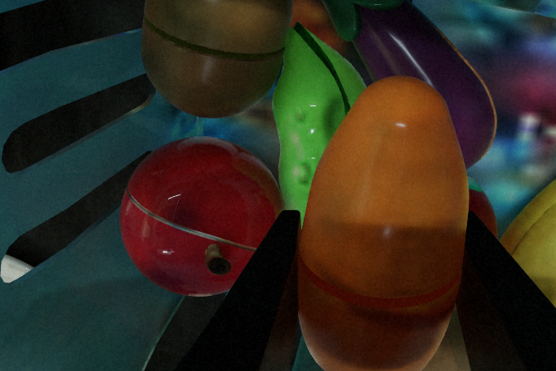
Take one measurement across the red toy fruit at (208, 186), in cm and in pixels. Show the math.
True span ~ 3.2 cm
Opposite edges: (194, 231), (224, 139)
Span in pixels = sqrt((224 - 194)**2 + (231 - 139)**2) = 97 px
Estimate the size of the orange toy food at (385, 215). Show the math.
True span ~ 4.0 cm
Opposite edges: (375, 297), (403, 75)
Span in pixels = sqrt((403 - 375)**2 + (297 - 75)**2) = 224 px
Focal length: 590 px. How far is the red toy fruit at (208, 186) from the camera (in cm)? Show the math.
Distance = focal length * true span / span in pixels = 590 * 3.2 / 97 = 19.5 cm
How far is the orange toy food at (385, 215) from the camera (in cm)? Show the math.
Distance = focal length * true span / span in pixels = 590 * 4.0 / 224 = 10.5 cm
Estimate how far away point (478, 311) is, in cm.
11.4
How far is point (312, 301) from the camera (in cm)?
11.9
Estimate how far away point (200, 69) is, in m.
0.167
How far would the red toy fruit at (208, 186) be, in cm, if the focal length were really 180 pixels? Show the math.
Distance = focal length * true span / span in pixels = 180 * 3.2 / 97 = 5.9 cm
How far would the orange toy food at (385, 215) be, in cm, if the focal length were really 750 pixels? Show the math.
Distance = focal length * true span / span in pixels = 750 * 4.0 / 224 = 13.4 cm
